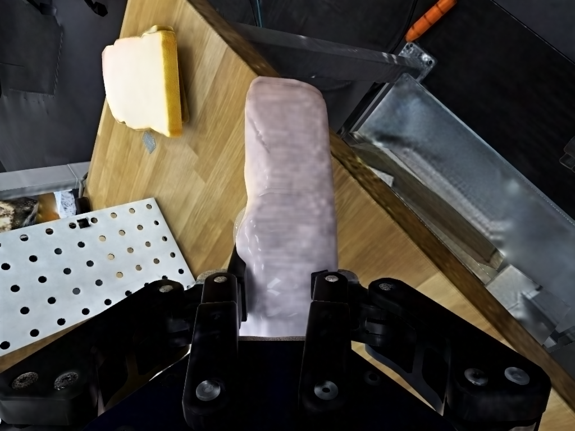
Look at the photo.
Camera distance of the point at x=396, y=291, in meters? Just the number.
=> 0.127
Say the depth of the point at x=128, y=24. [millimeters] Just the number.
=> 480
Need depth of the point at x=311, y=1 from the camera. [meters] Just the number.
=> 1.116
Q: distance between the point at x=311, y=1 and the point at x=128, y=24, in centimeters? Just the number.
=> 79.7
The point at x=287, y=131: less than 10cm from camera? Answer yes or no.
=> no
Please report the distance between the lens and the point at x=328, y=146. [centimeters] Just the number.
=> 17.0
